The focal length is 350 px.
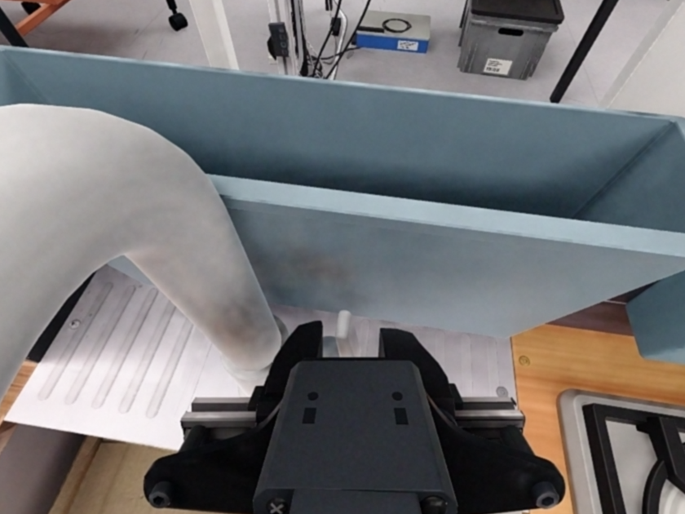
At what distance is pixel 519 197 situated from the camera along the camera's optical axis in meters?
0.152

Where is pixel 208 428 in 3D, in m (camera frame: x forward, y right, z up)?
(0.109, -0.040, -0.050)

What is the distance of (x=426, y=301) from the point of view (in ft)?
0.548

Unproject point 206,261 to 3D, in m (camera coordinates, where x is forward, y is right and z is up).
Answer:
(0.091, -0.034, -0.001)

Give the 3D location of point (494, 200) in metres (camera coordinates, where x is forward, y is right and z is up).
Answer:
(0.157, 0.069, 0.026)

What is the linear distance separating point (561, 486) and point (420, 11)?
6.391 feet

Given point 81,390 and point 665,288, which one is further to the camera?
point 81,390

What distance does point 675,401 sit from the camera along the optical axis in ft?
0.768

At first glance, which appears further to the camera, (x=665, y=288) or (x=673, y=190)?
(x=665, y=288)

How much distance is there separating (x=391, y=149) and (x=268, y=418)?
10.6 centimetres

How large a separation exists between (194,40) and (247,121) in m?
1.658

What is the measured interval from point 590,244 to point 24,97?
205 mm

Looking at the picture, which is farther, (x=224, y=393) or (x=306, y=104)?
(x=224, y=393)

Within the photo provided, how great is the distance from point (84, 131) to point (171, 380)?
0.750ft

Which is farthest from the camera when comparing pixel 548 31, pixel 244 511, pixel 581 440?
pixel 548 31

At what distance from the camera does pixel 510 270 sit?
0.396ft

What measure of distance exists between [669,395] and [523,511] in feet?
0.430

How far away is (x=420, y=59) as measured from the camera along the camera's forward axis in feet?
4.524

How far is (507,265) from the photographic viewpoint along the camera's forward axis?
118 millimetres

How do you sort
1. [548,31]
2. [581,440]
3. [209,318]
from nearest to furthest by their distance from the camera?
[209,318] → [581,440] → [548,31]

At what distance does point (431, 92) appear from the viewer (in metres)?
0.118

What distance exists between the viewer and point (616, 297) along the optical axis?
214 millimetres

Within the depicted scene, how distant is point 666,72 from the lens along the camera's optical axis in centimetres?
10.2
